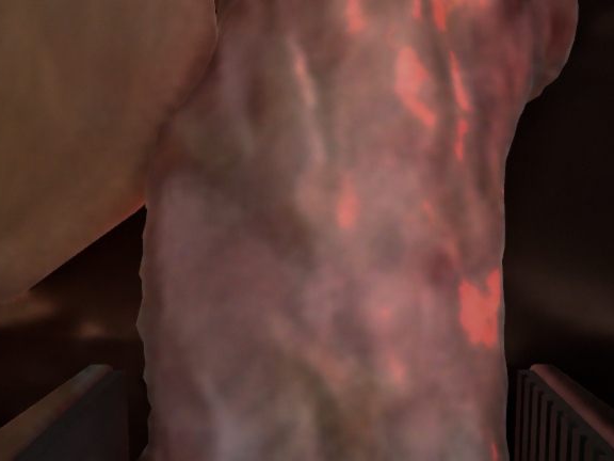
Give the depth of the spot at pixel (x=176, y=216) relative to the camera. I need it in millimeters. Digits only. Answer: 96
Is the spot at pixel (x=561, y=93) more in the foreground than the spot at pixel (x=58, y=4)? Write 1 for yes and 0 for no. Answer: 0
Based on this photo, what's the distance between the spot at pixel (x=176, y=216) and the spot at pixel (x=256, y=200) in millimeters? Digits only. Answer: 14
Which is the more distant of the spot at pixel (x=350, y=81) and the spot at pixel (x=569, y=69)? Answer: spot at pixel (x=569, y=69)
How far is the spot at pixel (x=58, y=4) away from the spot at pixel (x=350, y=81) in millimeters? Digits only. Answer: 48
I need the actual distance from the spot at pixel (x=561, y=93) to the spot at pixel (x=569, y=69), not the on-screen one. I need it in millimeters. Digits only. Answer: 6
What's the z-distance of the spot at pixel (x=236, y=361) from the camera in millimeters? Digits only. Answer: 93
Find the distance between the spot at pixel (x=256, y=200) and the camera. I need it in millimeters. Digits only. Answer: 101
